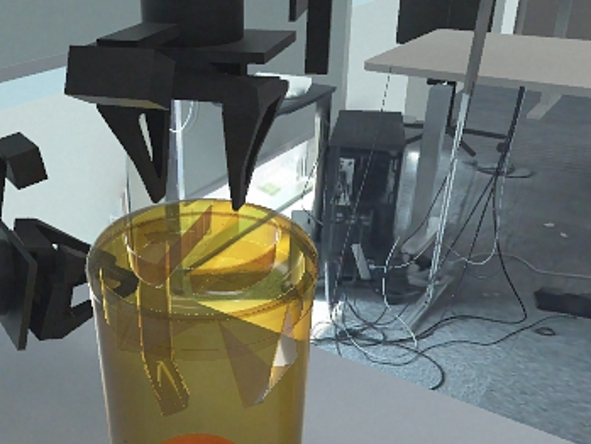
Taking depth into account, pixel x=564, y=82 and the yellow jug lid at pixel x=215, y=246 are 179.5 centimetres apart.
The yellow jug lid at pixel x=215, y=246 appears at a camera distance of 43.1 centimetres.
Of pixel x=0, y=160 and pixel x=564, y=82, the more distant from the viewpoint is pixel x=564, y=82.
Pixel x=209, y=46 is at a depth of 35.7 centimetres.
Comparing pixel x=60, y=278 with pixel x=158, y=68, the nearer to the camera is pixel x=158, y=68.
